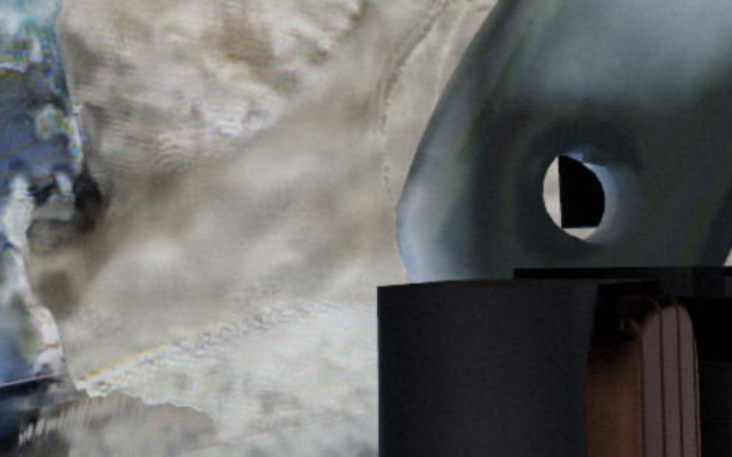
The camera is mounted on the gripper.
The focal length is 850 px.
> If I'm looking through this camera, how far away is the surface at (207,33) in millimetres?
189 mm.
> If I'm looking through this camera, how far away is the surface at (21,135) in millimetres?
234 mm.
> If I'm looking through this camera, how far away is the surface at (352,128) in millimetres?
197 mm.
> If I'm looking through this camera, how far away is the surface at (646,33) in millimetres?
76 mm.
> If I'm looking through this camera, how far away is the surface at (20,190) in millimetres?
237 mm.
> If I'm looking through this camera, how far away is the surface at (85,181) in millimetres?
228 mm.
